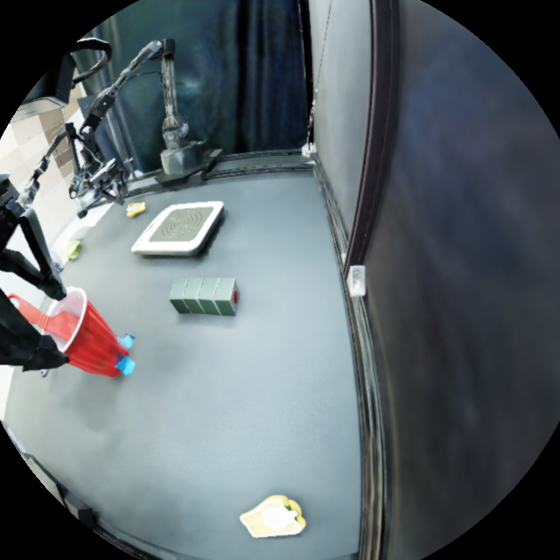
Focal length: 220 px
i need the depth for the white toy cooker @ x=181, y=225
Round it.

about 15 in

For this image, is the spot at x=417, y=356 less than 10 in away from the camera? Yes or no?

yes

How far are the dark green block @ x=179, y=290 and the yellow toy bell pepper @ x=277, y=514 from each other? Round it.

about 11 in

Is the dark green block @ x=179, y=290 set back farther from the camera than the yellow toy bell pepper @ x=277, y=514? Yes or no?

yes

In the actual world, the spot at x=424, y=359 is how far from the white toy cooker @ x=181, y=225? Round it.

about 17 in

I need the actual distance from the spot at x=417, y=356 to the spot at x=223, y=481, not the on-screen one. Round it.

about 9 in

how much further back is the spot at x=151, y=115 compared to the spot at x=424, y=359
Round it.

about 17 in

Which of the two, the spot at x=409, y=392 or the spot at x=354, y=327, is further from the camera?

the spot at x=354, y=327

